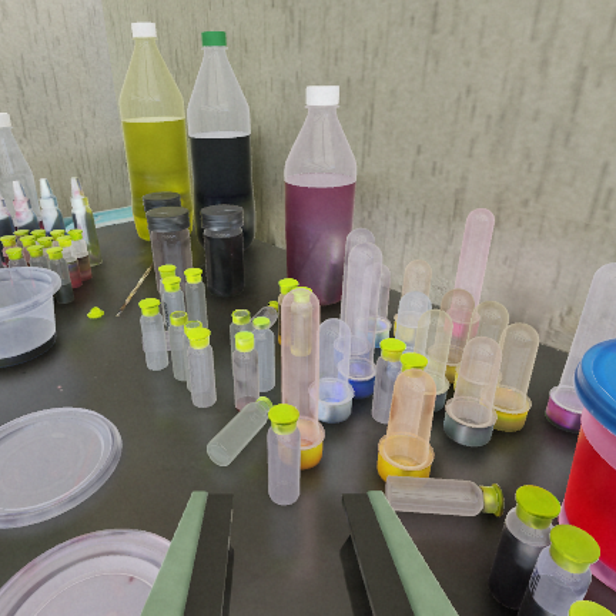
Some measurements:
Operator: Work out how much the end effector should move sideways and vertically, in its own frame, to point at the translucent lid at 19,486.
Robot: Left 15.4 cm and down 6.9 cm
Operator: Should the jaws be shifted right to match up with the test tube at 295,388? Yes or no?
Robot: Yes
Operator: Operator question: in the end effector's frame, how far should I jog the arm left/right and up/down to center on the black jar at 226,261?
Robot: Left 4.6 cm and up 4.7 cm
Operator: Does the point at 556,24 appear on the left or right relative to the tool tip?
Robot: Right
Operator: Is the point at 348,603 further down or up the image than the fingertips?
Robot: Down
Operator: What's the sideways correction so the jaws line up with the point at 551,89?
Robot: Right 21.4 cm
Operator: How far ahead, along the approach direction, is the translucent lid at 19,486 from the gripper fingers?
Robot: ~13.7 cm
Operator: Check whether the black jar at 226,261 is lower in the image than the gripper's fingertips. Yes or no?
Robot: No
